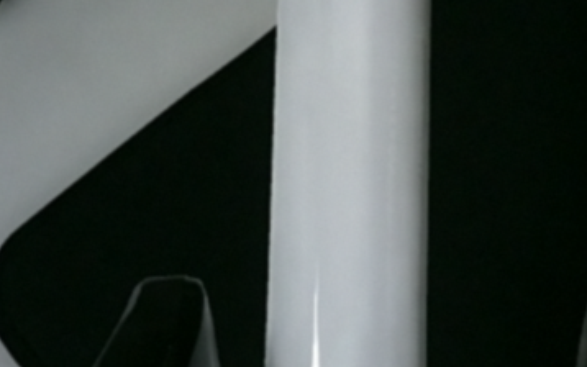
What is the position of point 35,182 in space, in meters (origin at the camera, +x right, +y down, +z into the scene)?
(-0.062, -0.001, 0.278)

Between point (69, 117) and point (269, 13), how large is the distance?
57 millimetres

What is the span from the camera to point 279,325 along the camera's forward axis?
10.5cm

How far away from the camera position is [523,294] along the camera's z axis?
25.2 centimetres

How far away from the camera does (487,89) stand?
0.27 meters

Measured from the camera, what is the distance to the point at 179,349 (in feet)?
0.31

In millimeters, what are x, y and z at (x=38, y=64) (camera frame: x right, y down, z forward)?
(-65, -31, 291)

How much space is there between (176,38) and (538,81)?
94 mm

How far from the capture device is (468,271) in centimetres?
25.6

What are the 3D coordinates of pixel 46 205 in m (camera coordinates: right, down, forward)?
(-0.058, 0.005, 0.272)

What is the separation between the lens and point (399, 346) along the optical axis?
10.3 cm

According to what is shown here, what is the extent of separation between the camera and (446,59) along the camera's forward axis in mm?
278

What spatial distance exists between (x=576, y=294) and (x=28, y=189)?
13.3cm

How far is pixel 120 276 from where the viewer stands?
0.863 feet

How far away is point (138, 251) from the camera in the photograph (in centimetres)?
26.5

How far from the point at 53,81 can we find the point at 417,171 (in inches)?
7.79
